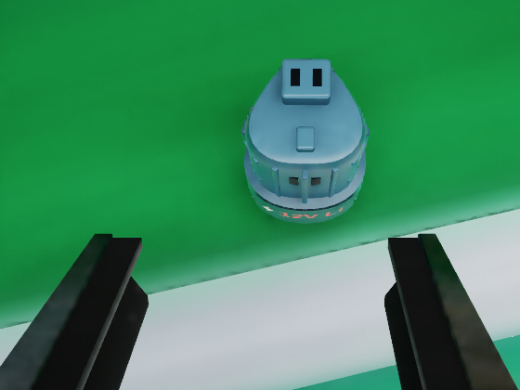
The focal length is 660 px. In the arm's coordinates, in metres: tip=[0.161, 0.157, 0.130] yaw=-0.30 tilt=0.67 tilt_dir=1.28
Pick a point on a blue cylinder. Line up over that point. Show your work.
Blue cylinder: at (284, 128)
Spot straight below the gripper: (277, 286)
Error right in the picture ~ 0.004 m
Error up in the picture ~ 0.041 m
Picture right, in the arm's axes = (cos(yaw), sin(yaw)) = (cos(-0.30), sin(-0.30)) = (0.955, -0.296)
Picture up, in the arm's axes = (-sin(yaw), cos(yaw)) = (0.296, 0.955)
Move = error right * picture right + error up * picture up = 0.004 * (0.955, -0.296) + 0.041 * (0.296, 0.955) = (0.016, 0.038) m
Target = tip + move = (0.161, 0.157) + (0.016, 0.038) = (0.177, 0.195) m
Length of the move = sqrt(0.016**2 + 0.038**2) = 0.041 m
Already lined up (within 0.02 m)? 0.041 >= 0.02, so no
